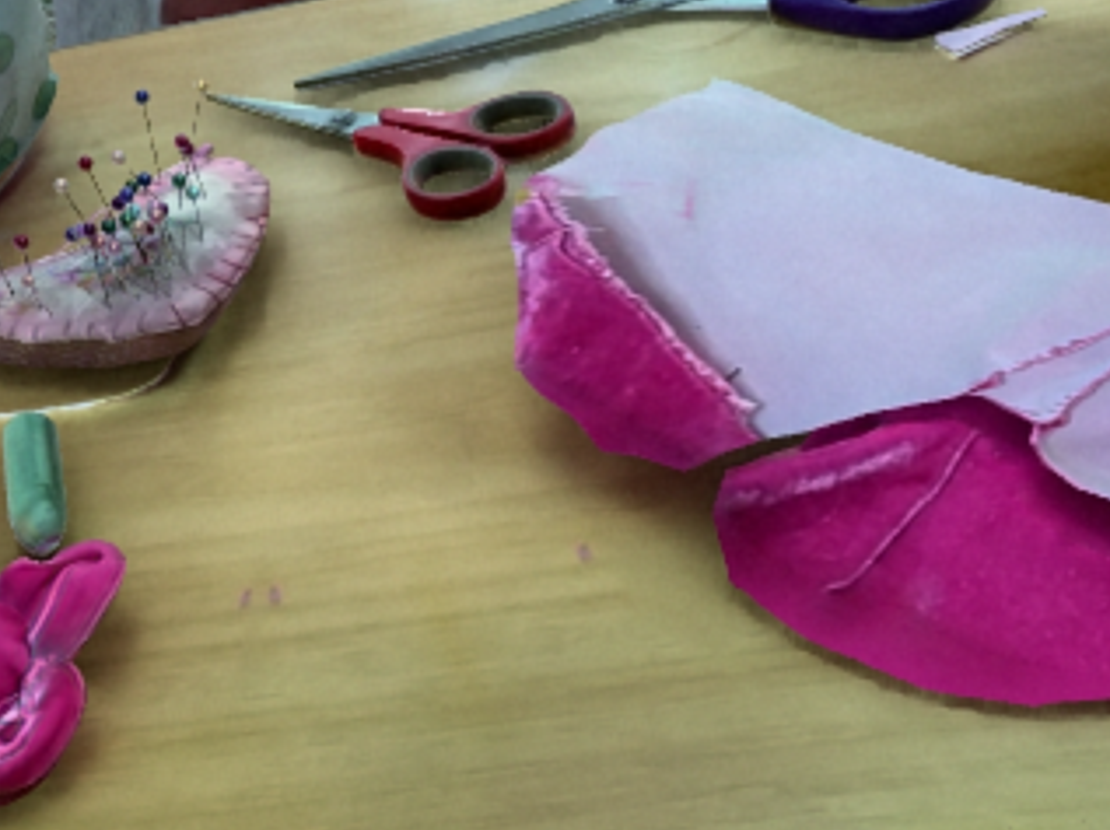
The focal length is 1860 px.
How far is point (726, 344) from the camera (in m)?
0.40
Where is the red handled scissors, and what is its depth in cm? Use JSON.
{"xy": [418, 141], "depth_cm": 53.3}
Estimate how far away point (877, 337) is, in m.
0.39
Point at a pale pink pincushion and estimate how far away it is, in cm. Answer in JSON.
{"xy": [85, 316], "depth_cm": 48.3}
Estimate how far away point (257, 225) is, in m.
0.50
